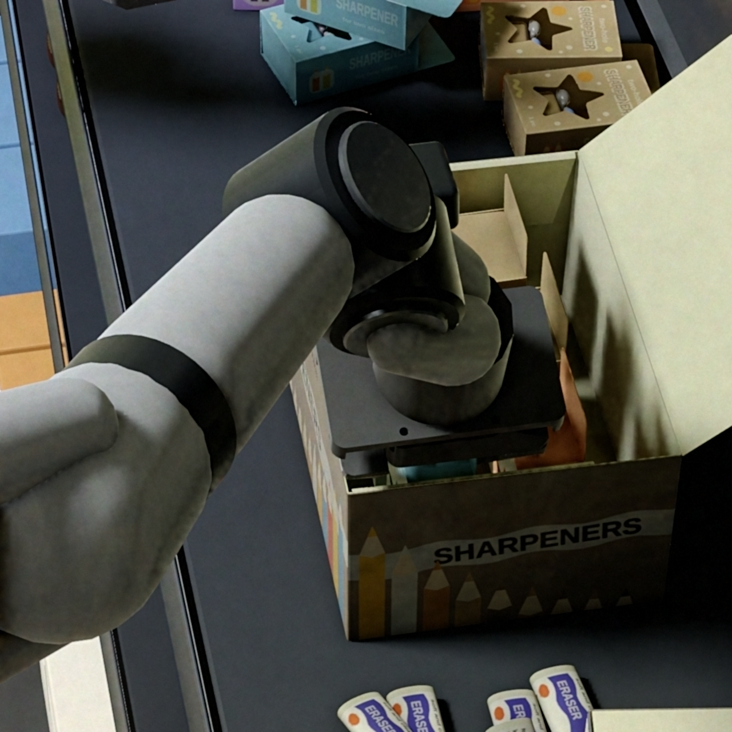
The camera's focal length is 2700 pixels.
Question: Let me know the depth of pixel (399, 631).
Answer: Around 1.24 metres

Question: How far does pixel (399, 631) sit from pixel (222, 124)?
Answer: Around 0.38 metres

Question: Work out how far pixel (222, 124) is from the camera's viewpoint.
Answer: Around 1.50 metres

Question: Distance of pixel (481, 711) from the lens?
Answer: Around 1.22 metres

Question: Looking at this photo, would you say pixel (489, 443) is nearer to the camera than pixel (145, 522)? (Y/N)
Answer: N

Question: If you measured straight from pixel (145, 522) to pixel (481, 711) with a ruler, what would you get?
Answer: Around 0.42 metres

